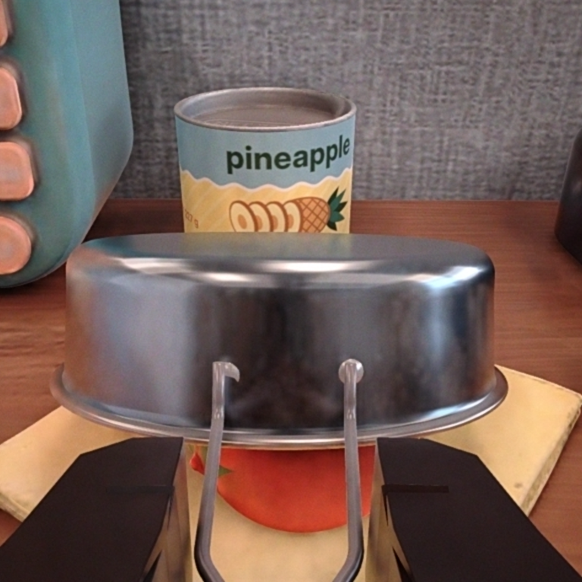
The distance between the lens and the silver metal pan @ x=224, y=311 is 10.4 centimetres.
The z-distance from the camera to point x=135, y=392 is 11.1 centimetres.
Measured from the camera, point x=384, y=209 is 30.6 centimetres away.
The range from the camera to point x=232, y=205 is 22.9 centimetres.
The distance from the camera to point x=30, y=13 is 18.9 centimetres.
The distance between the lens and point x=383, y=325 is 10.7 centimetres.
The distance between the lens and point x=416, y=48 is 29.4 centimetres.
